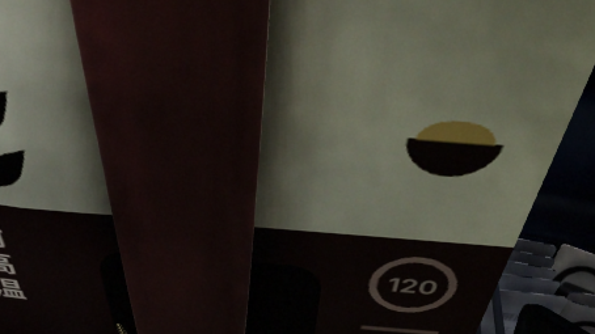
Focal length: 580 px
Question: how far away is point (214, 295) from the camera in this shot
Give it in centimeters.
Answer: 6.5 cm

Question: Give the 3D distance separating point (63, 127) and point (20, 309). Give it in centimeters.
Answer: 3.4 cm

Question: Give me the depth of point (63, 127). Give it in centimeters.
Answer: 5.9 cm

